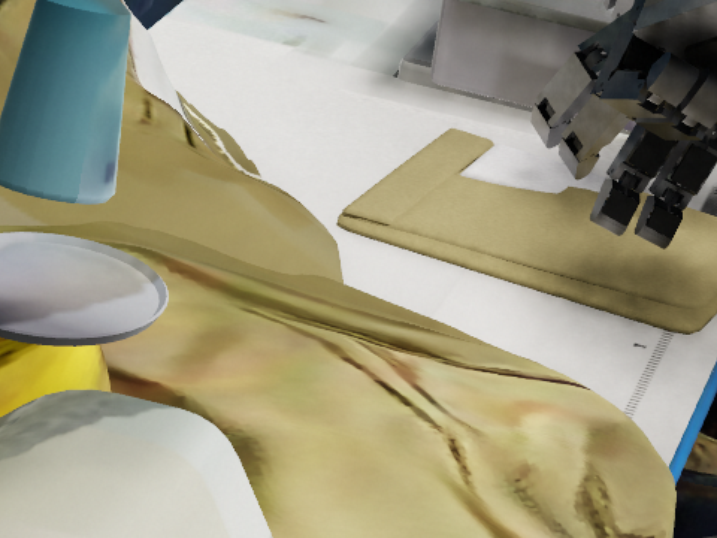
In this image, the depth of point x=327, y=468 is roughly 5.3 ft.
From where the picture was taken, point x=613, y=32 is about 6.6 ft away.
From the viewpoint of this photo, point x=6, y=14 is 6.3 ft away.
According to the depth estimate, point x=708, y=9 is 5.8 ft from the camera.
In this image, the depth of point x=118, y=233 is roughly 6.1 ft.
